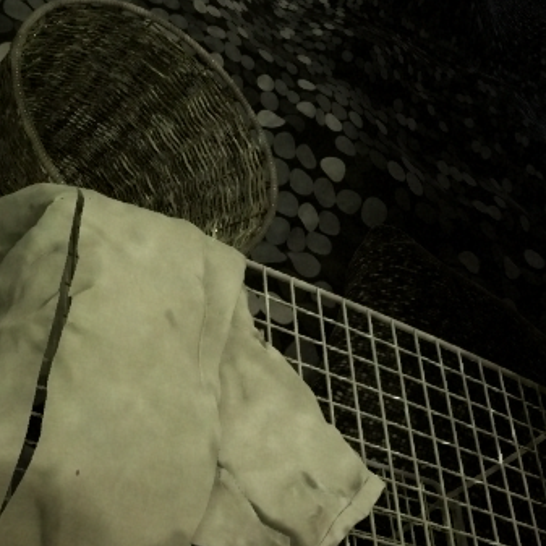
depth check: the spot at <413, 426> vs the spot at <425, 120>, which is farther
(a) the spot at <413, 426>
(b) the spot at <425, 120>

(b) the spot at <425, 120>

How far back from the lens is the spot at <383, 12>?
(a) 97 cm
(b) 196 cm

(b) 196 cm

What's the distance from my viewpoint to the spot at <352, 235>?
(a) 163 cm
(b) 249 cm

(a) 163 cm

